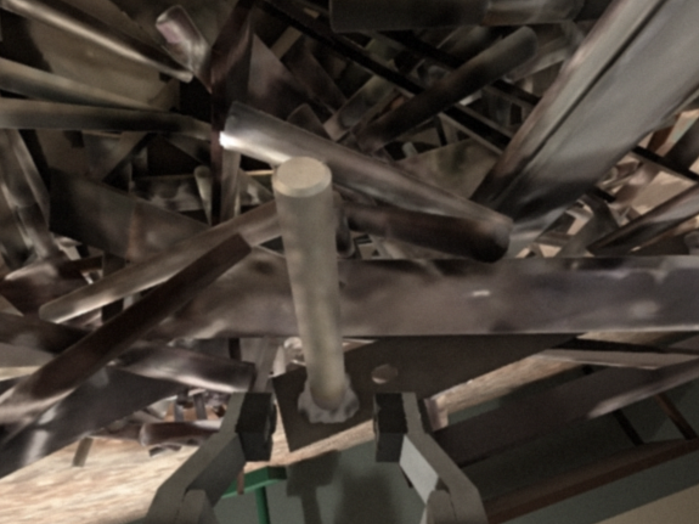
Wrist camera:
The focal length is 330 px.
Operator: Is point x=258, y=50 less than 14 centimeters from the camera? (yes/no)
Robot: No.
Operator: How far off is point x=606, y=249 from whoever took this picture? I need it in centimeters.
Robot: 22.3
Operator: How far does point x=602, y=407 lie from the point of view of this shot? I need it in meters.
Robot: 0.250
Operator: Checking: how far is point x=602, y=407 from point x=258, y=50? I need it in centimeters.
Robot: 34.0
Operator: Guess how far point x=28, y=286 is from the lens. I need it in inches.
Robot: 8.8
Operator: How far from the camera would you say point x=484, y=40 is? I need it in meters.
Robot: 0.178
